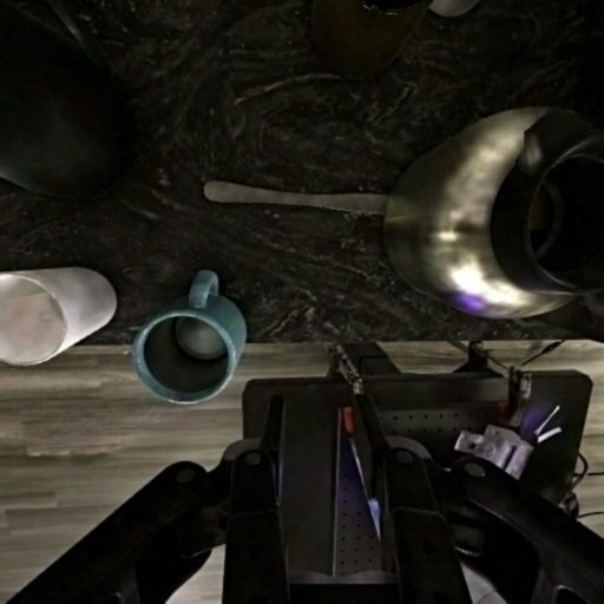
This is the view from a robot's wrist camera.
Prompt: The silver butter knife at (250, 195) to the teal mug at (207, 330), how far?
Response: about 15 cm

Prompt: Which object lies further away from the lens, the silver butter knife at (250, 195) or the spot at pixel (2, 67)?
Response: the silver butter knife at (250, 195)

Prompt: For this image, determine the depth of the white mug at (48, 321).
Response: about 29 cm

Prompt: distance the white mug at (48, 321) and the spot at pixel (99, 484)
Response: about 146 cm

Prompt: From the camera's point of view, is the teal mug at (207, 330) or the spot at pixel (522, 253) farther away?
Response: the teal mug at (207, 330)

